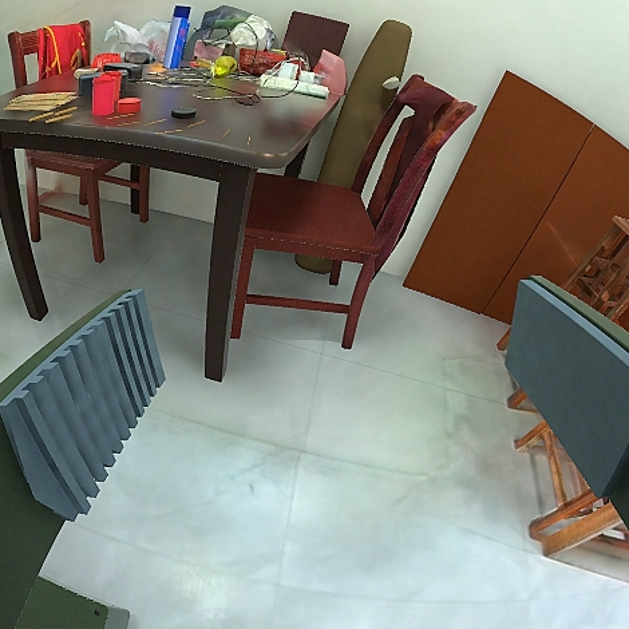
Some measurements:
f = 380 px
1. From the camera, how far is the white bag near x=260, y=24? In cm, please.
approximately 103.7 centimetres
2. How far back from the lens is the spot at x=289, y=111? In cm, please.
approximately 86.3 centimetres
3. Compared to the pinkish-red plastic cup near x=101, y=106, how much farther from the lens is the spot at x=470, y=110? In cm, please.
approximately 17.5 centimetres
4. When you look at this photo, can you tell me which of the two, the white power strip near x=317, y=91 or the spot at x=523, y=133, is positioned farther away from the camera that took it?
the spot at x=523, y=133
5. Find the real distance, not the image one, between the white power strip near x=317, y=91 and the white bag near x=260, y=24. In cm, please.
approximately 35.9 centimetres
